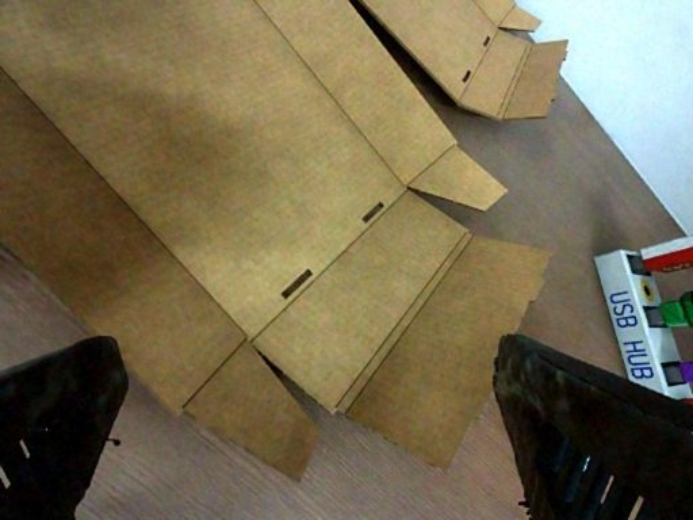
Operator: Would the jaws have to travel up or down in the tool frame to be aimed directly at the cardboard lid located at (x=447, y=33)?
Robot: Up
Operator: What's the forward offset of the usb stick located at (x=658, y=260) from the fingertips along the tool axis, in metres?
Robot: 0.264 m
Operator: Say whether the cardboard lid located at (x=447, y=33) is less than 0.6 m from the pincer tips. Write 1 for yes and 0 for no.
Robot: 1
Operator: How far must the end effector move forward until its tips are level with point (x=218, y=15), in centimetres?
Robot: 23.1 cm
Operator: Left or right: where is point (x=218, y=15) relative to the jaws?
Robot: Left
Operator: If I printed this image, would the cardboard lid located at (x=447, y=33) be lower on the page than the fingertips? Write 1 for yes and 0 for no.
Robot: 0
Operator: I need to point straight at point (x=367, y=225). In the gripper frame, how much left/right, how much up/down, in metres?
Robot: 0.023 m right, then 0.029 m down
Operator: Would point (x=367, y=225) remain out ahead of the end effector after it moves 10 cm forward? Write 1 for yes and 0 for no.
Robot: 1
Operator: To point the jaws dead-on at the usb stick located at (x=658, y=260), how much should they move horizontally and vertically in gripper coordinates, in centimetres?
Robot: 31.2 cm right, then 9.3 cm down
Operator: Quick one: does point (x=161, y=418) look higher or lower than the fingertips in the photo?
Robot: Lower
